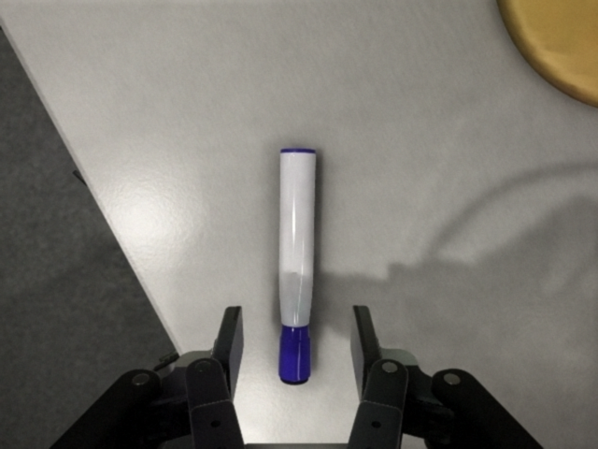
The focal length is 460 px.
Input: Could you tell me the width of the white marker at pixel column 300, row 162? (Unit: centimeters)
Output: 1.8
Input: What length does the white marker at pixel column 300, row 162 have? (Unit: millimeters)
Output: 95
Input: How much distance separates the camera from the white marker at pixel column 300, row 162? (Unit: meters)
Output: 0.239
